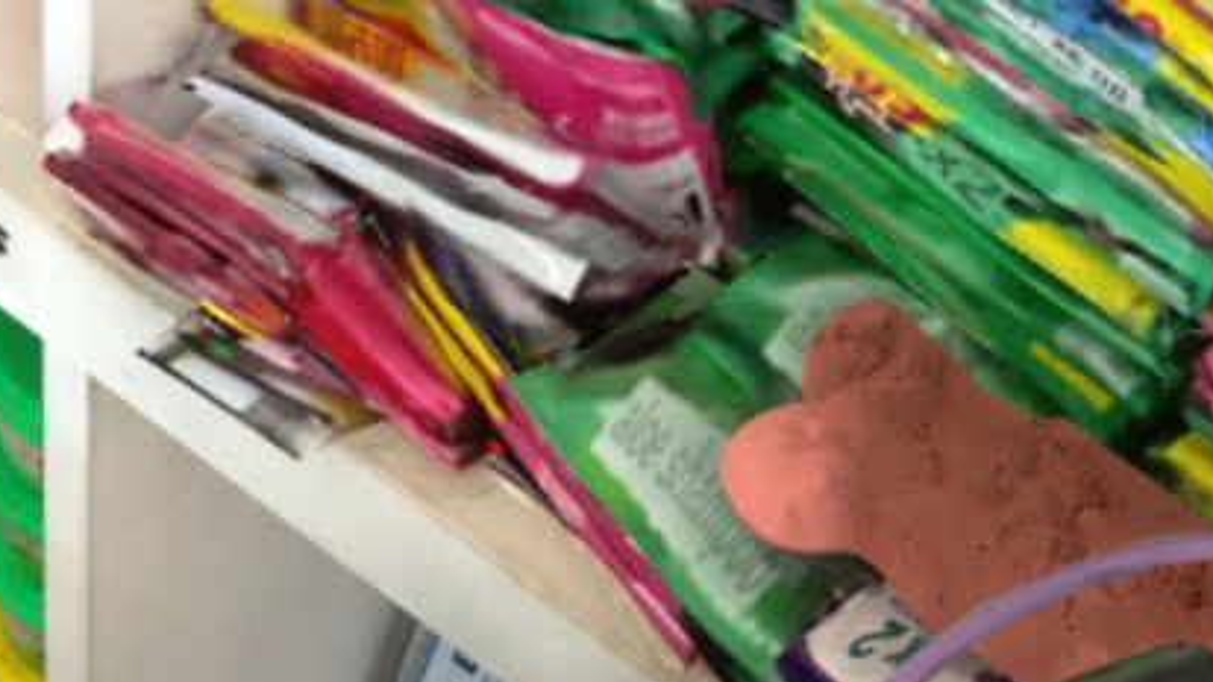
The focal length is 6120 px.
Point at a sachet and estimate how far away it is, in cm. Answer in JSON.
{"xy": [348, 318], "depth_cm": 171.2}
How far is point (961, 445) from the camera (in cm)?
166.6
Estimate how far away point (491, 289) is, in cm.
171.9
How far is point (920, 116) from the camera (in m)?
1.706
